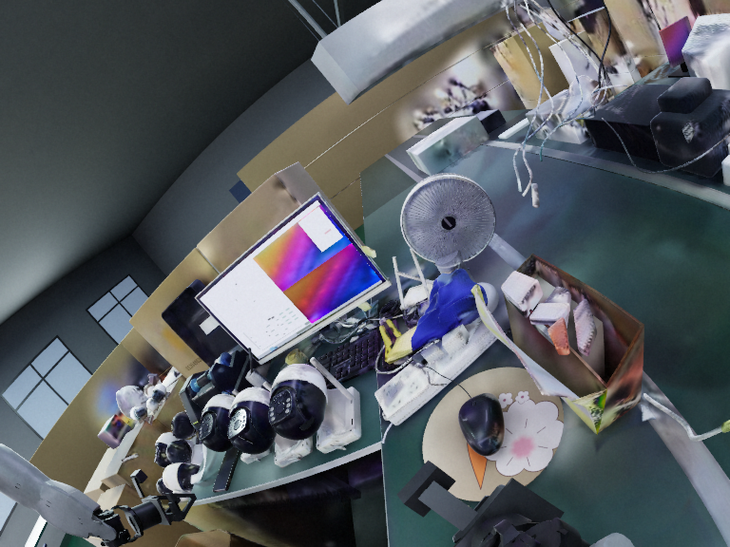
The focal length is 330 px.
the monitor located at column 278, row 305–the surface at column 502, row 160 distance (millimetres): 1067
the open box located at column 577, row 390 camera depth (millimetres): 329
closer one (the white desk fan located at column 462, row 228, the monitor located at column 278, row 305): white desk fan
the surface at column 620, row 514 distance from lens (millimetres): 204
the surface at column 600, row 383 camera depth (millimetres): 265
the surface at column 190, row 399 z-depth (millimetres): 893
the white desk fan located at column 462, row 228 / the open box located at column 577, row 390 distance (millimetres): 342
